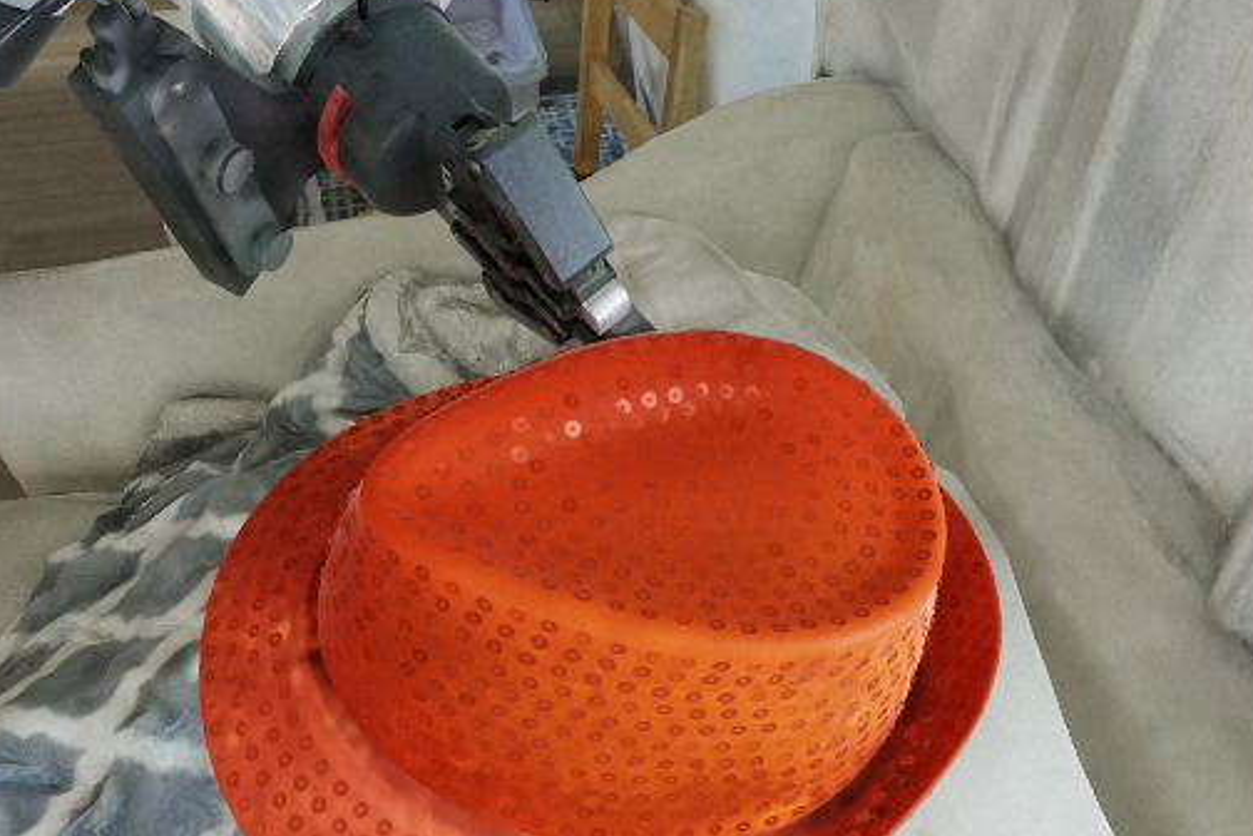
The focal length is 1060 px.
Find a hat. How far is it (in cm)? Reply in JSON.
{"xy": [538, 665], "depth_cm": 26.4}
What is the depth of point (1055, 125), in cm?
71.5
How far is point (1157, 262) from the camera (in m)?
0.679
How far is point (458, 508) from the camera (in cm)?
27.4
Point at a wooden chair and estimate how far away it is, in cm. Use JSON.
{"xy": [657, 3], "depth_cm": 116.0}
